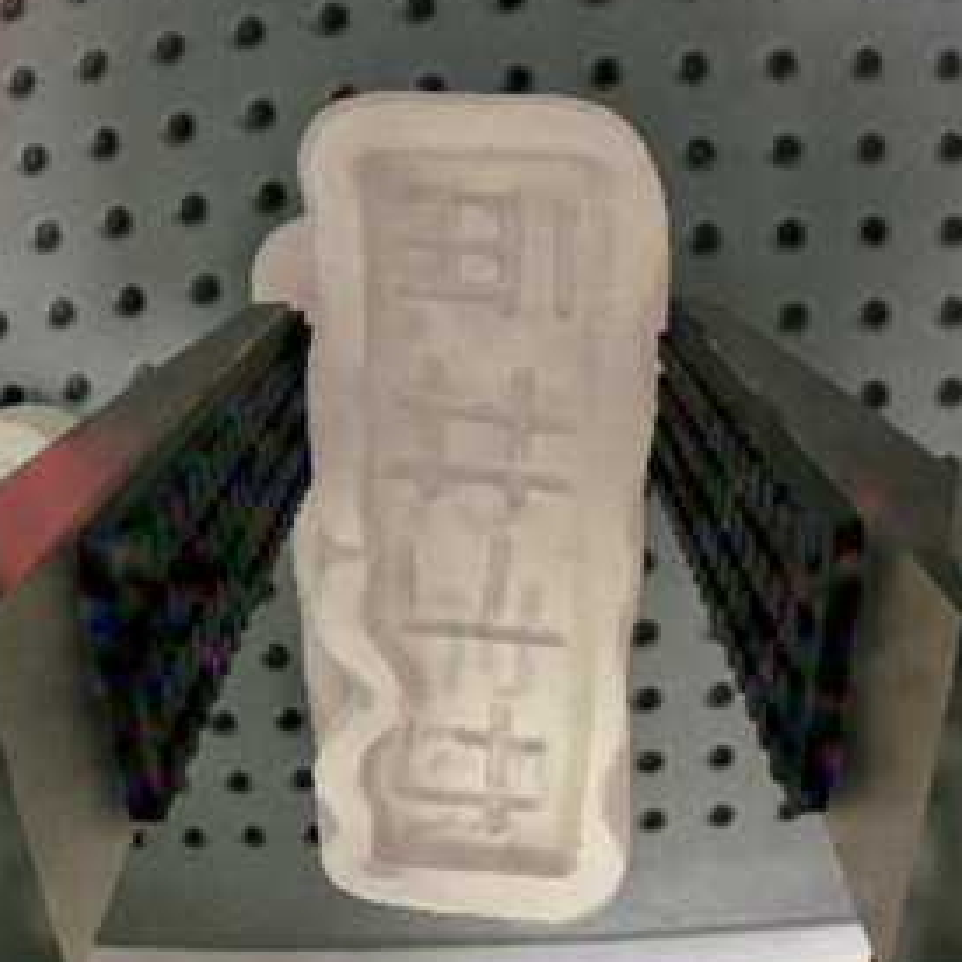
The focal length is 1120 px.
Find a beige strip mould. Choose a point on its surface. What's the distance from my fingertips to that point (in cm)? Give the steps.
Where the fingertips would meet: at (480, 387), depth ≈ 12.9 cm
Beige strip mould: at (526, 414), depth ≈ 12.6 cm
Ahead = object depth − fingertip depth = 12.6 − 12.9 = -0.3 cm
Right of the fingertips ≈ 0.5 cm
Down from the fingertips ≈ 0.4 cm
Total distance = √(ahead² + right² + down²) = √((-0.3)² + 0.5² + 0.4²) = 0.7 cm
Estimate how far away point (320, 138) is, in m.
0.109
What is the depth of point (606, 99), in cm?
15.1
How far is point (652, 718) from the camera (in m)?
0.195
